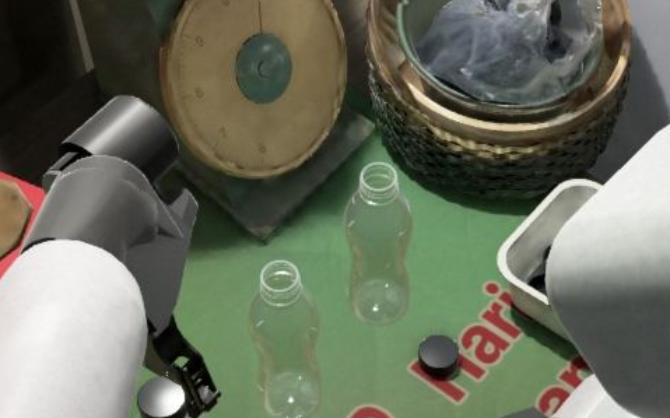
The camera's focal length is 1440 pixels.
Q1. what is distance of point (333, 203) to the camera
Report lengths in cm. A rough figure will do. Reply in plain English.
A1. It's roughly 154 cm from the lens.

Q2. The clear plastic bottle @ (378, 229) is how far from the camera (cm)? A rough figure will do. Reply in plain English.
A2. About 132 cm.

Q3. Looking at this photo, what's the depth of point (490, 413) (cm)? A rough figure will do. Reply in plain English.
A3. About 138 cm from the camera.

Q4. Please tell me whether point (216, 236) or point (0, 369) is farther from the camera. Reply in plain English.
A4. Point (216, 236), I'd say.

